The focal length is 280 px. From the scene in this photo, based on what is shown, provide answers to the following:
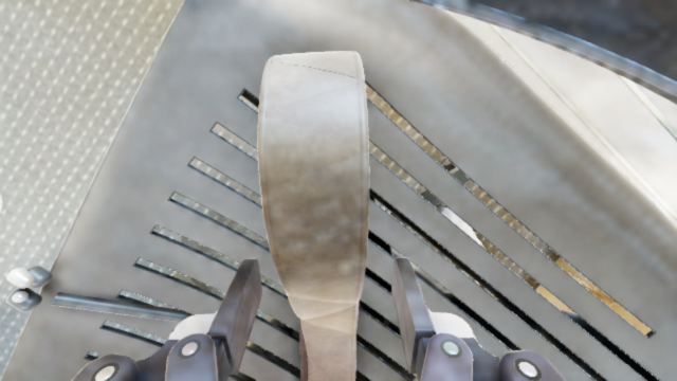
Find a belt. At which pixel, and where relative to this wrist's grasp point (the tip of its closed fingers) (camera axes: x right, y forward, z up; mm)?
(299, 120), offset (-8, -36, 60)

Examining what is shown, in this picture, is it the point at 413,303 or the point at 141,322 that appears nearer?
the point at 413,303

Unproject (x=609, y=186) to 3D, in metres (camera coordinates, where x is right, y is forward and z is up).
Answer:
(0.197, 0.202, 0.003)

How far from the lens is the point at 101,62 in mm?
542

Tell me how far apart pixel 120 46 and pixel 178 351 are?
0.677 m

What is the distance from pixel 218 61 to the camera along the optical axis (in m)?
0.155

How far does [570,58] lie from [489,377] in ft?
1.022

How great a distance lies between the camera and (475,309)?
0.229 meters

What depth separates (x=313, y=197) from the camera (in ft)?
0.308

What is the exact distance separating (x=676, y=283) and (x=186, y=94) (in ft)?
1.190

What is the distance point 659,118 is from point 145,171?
0.406m

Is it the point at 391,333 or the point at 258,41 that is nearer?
the point at 258,41

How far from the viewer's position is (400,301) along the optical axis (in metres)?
0.108

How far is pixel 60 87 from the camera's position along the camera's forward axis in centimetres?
55.0

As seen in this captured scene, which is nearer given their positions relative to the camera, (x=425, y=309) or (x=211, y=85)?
(x=425, y=309)

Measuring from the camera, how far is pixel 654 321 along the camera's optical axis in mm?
213

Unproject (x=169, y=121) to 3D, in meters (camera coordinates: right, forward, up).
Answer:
(-0.095, 0.157, 0.039)

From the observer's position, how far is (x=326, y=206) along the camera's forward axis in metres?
0.095
